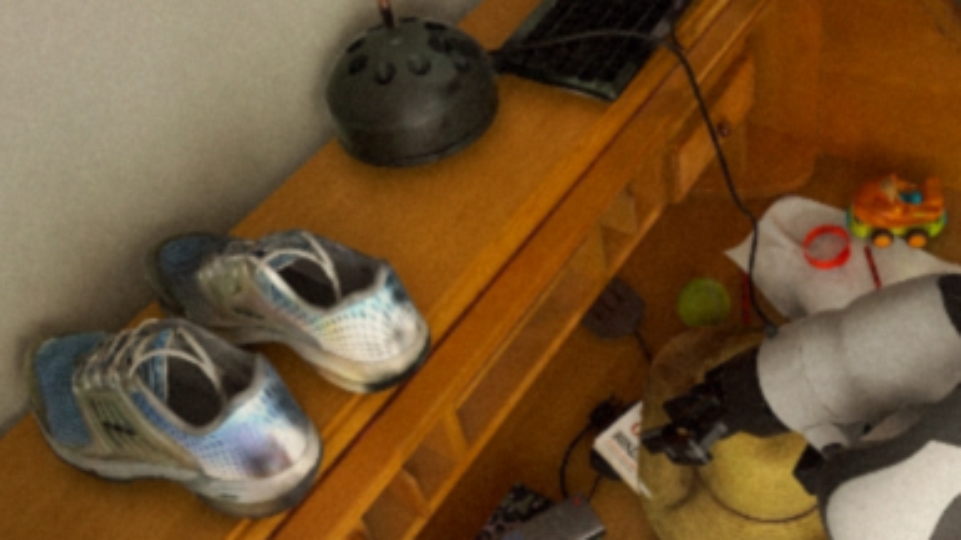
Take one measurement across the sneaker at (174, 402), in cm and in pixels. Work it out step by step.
Real span ≈ 11.9 cm
Opposite edges: (153, 480), (196, 326)
Span in pixels = √((196 − 153)² + (480 − 326)²) = 160 px
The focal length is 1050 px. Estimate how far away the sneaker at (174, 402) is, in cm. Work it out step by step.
Distance = focal length × real span ÷ span in pixels = 1050 × 11.9 ÷ 160 = 78.1 cm
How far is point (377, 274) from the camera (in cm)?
75.6
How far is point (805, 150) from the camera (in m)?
1.498
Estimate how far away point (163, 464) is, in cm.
74.2
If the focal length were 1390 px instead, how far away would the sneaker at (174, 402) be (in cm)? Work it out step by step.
Distance = focal length × real span ÷ span in pixels = 1390 × 11.9 ÷ 160 = 103.4 cm
